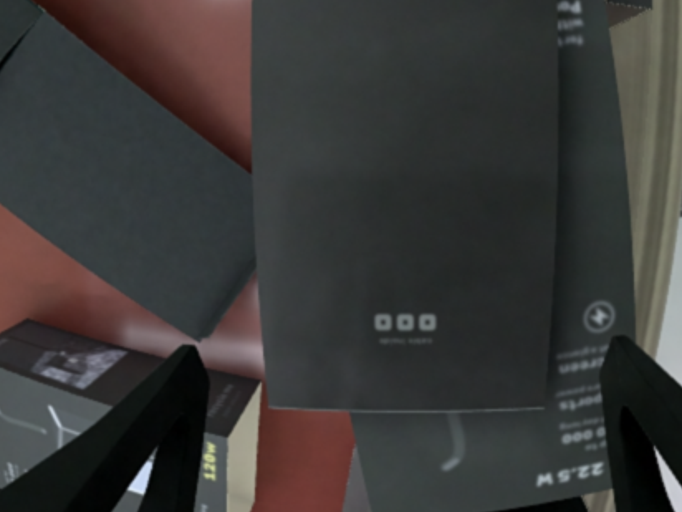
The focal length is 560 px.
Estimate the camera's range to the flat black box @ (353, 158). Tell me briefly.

Looks like 15.2 centimetres.

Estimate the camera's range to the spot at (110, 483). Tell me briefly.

Looks like 8.2 centimetres.

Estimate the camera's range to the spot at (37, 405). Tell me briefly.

Looks like 29.0 centimetres.

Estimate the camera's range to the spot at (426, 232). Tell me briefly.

Looks like 15.4 centimetres.

